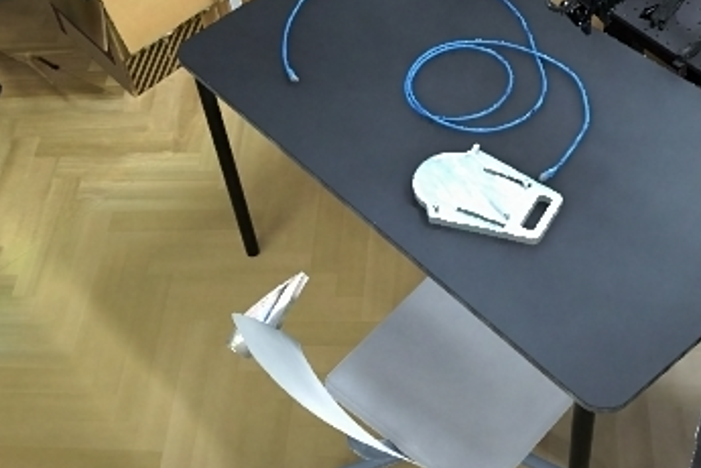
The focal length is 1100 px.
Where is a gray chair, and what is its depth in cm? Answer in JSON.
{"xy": [468, 379], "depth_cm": 221.1}
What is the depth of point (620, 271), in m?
1.95
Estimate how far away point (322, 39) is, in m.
2.48
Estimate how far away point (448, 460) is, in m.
2.11
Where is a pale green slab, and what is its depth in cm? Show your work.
Position in the image: (439, 190)
Edge pixels: (414, 175), (560, 207)
Span in the image = sqrt((560 - 414)**2 + (207 - 175)**2) = 149 px
Physical span ~ 28.6 cm
Distance from the camera = focal length * physical span / span in the image = 1100 * 28.6 / 149 = 211.1 cm
